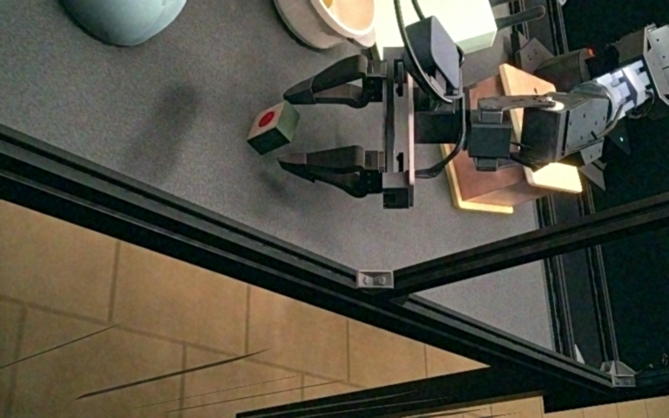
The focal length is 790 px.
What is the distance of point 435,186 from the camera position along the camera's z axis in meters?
0.94

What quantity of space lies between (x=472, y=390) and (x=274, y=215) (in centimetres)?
69.9

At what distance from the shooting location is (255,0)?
769mm

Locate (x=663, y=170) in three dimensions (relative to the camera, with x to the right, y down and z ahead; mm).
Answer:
(538, -63, 1289)

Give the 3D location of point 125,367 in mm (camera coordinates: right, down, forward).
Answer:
(-381, 289, 1440)

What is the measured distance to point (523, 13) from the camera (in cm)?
88.0

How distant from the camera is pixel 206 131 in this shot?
0.66m

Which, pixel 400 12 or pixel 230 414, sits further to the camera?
pixel 230 414

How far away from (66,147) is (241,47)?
0.23m

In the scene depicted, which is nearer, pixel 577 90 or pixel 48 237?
pixel 577 90

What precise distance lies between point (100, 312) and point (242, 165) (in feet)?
2.79

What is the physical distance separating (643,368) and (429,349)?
1083mm

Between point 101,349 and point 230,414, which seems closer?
point 101,349

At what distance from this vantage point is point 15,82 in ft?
1.74

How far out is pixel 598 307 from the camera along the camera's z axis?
123.3 centimetres

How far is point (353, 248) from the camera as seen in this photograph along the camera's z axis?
77.8 centimetres

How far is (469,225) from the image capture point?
98.4 centimetres
